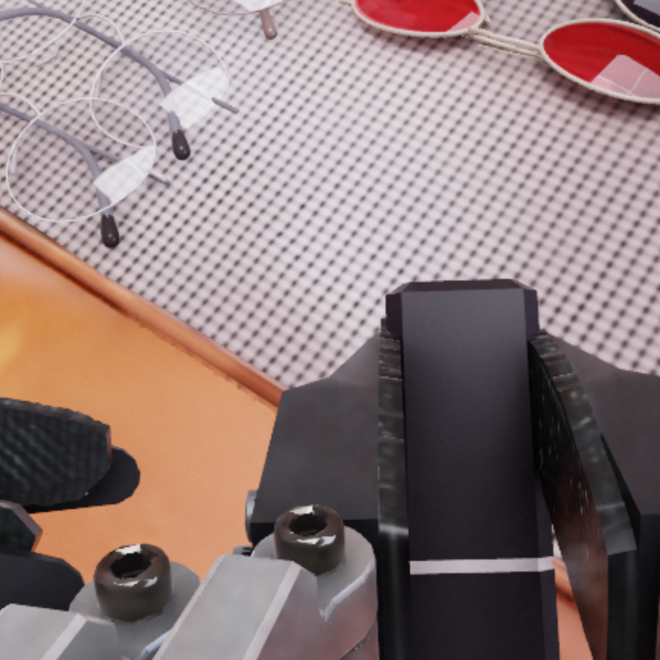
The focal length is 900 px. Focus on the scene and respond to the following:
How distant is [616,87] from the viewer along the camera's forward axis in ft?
0.890

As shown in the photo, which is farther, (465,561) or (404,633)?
(465,561)

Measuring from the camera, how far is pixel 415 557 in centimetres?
11.6

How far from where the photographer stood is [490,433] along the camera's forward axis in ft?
0.384

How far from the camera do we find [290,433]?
0.302 ft

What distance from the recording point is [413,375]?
11.9 cm

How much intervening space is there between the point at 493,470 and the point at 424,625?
0.070 feet

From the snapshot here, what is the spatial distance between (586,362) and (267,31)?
9.63 inches

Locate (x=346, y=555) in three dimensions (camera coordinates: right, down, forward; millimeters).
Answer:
(1, 17, 71)

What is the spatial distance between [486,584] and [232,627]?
2.68 inches

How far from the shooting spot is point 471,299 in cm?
12.0

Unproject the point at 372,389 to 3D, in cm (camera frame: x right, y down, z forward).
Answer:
(0.5, 0.7, 10.0)

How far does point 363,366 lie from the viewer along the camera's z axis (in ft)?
0.365

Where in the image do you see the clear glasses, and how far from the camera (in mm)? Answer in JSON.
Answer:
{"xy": [84, 180], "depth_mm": 299}

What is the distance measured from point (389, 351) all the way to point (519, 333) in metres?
0.019

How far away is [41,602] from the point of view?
0.091m

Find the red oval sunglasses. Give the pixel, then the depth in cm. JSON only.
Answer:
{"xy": [639, 49], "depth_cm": 27.4}

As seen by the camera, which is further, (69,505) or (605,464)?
(69,505)

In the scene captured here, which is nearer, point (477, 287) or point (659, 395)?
point (659, 395)
